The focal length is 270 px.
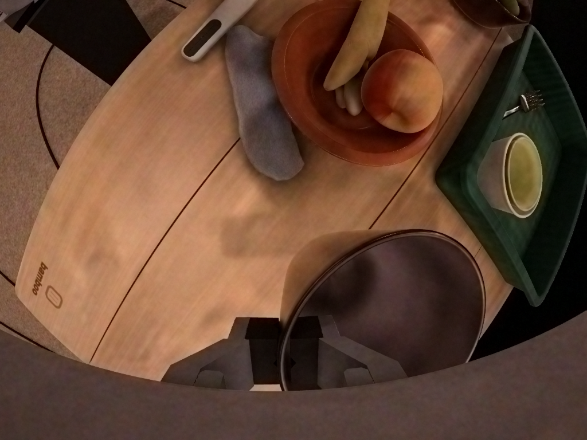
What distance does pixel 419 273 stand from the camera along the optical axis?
10.9cm

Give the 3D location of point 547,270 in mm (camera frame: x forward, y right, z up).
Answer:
(261, 374, -74)

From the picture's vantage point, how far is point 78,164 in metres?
0.205

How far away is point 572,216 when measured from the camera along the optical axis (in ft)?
0.829

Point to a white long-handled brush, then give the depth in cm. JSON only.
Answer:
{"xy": [197, 44], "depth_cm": 20.0}

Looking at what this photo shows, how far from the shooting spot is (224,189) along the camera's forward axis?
0.234 metres

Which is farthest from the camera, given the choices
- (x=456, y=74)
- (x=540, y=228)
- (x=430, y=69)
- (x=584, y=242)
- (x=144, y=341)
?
(x=584, y=242)

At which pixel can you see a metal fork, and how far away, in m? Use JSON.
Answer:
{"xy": [524, 100], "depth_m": 0.279}

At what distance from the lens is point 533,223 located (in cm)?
31.1

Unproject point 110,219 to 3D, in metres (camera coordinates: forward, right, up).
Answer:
(0.218, -0.180, 0.000)

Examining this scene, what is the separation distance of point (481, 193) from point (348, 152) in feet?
0.436

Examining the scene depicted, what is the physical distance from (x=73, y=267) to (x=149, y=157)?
0.151 metres

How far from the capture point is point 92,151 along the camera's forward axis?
0.206 m

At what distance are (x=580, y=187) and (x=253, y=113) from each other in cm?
51.7

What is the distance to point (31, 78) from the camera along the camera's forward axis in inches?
19.55

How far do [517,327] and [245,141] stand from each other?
64.9cm

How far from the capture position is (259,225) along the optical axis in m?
0.244

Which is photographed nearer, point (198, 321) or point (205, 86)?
point (205, 86)

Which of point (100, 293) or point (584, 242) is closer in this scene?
point (100, 293)
